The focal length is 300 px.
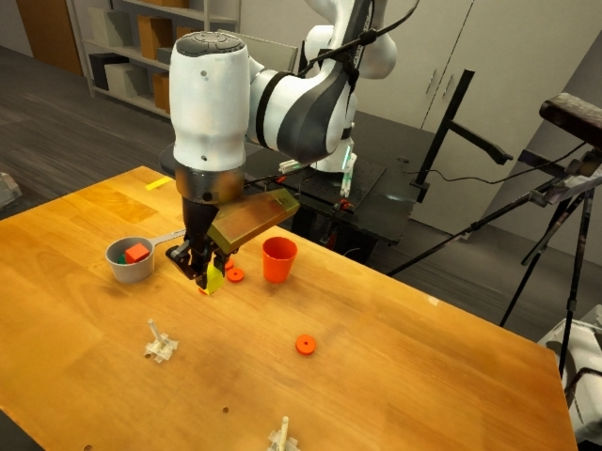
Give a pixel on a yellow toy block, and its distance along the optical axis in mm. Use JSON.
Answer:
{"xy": [215, 279], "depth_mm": 506}

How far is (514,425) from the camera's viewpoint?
51.3 centimetres

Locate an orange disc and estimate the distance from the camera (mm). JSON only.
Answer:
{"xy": [308, 345], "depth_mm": 557}

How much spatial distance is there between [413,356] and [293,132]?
0.489 m

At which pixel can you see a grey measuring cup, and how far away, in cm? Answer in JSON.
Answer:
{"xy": [131, 274], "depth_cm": 59.3}

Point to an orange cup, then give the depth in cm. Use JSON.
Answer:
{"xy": [283, 251], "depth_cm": 69.4}

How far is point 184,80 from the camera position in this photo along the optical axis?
29.8cm

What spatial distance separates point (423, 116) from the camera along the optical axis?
76.33 inches

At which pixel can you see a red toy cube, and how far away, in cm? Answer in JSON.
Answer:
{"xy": [136, 250], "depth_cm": 58.8}

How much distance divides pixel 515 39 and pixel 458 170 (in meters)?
0.744

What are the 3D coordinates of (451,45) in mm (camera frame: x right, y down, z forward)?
(853, -1017, 1706)

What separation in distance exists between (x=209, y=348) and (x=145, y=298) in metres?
0.171

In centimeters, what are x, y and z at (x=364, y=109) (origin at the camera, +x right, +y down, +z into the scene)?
(43.8, -80.1, 208.1)

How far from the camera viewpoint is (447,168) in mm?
2027

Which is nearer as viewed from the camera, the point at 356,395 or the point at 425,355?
the point at 356,395

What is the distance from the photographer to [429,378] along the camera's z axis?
556 mm

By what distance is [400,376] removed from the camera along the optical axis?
0.549m

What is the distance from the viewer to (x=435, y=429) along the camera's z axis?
48.6cm

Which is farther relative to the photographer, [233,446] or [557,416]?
[557,416]

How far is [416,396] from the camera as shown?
0.525 m

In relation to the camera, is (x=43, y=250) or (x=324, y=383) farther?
(x=43, y=250)

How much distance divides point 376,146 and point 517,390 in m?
1.086

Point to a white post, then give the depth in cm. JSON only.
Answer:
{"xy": [276, 446], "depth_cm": 42.9}
